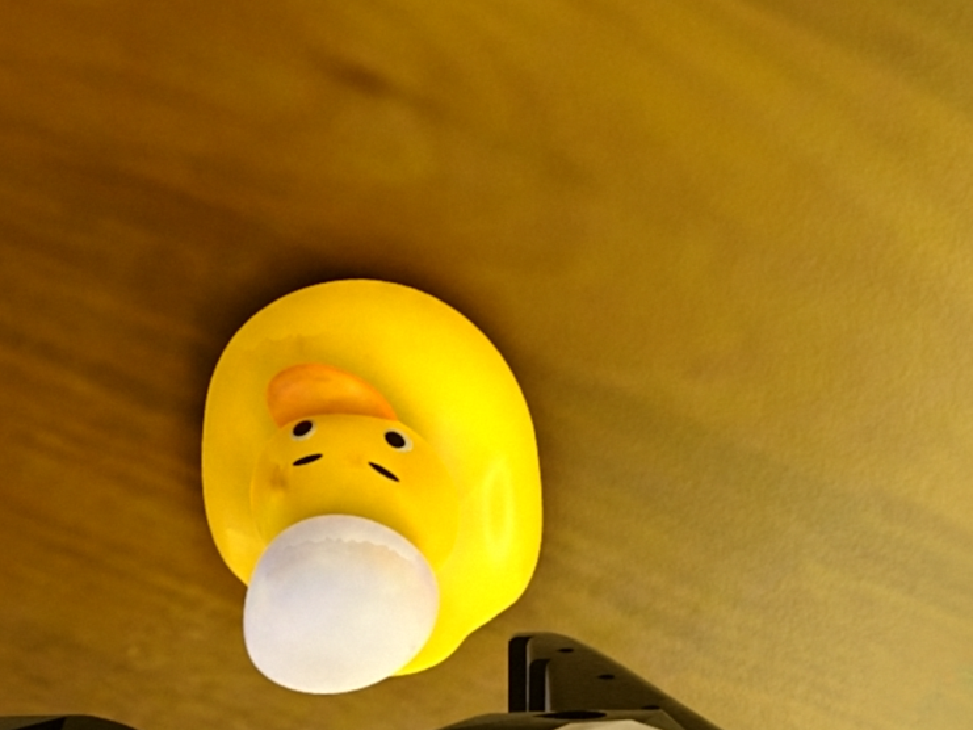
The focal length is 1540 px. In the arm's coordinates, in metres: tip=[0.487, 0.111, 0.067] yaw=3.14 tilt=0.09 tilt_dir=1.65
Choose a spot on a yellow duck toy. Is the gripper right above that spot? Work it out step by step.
Yellow duck toy: at (382, 524)
Where the gripper would land: (396, 620)
Error right in the image ≈ -0.002 m
Error up in the image ≈ 0.009 m
Image right, in the arm's axes = (cos(yaw), sin(yaw)) = (cos(3.14), sin(3.14)) = (-1.000, 0.002)
Image up, in the arm's axes = (-sin(yaw), cos(yaw)) = (-0.002, -1.000)
Move = error right · image right + error up · image up = -0.002 · (-1.000, 0.002) + 0.009 · (-0.002, -1.000) = (0.002, -0.009) m
New position = tip + move = (0.487, 0.111) + (0.002, -0.009) = (0.489, 0.102) m
Length of the move = √(0.002² + (-0.009)²) = 0.009 m
Lined up (within 0.02 m)? 0.009 < 0.02, so yes
